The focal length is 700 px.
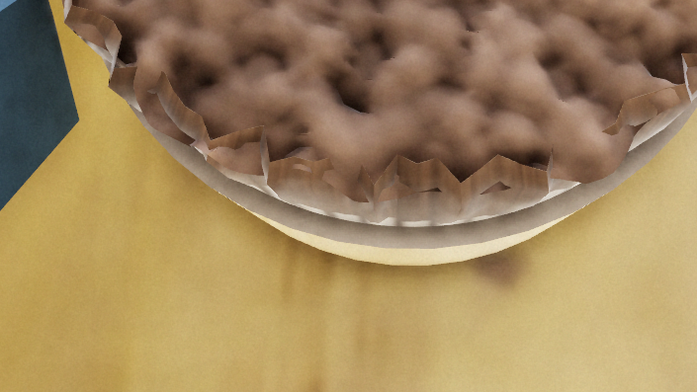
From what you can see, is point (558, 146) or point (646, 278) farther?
point (646, 278)

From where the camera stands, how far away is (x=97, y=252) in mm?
131

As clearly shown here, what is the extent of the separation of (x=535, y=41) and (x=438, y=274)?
0.063m

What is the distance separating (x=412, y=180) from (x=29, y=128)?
5.0cm

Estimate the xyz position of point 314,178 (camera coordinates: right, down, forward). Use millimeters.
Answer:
(-3, -2, 73)

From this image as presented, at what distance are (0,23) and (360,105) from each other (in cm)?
4.4

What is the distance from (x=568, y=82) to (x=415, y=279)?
0.062 meters

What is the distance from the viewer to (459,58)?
0.235ft

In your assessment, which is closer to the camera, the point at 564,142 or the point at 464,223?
the point at 564,142

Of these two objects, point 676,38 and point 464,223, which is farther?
point 464,223

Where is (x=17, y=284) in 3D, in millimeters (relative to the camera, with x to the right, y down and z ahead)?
(-59, 16, 131)

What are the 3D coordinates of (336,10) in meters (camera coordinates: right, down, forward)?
(-0.001, -0.020, 0.074)

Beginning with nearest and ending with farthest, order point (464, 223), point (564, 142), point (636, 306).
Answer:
1. point (564, 142)
2. point (464, 223)
3. point (636, 306)

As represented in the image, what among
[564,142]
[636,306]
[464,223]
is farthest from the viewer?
[636,306]

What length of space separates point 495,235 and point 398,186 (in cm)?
2.4

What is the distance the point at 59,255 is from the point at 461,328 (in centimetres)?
7.4

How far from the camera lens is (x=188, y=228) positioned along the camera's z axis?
0.130 metres

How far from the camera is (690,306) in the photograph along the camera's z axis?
120mm

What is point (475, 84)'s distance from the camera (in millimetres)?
70

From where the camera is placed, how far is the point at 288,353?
0.125 metres

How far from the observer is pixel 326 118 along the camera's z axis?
0.232 ft

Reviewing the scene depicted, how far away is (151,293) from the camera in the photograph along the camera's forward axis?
129 mm

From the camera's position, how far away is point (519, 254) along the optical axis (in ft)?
0.409
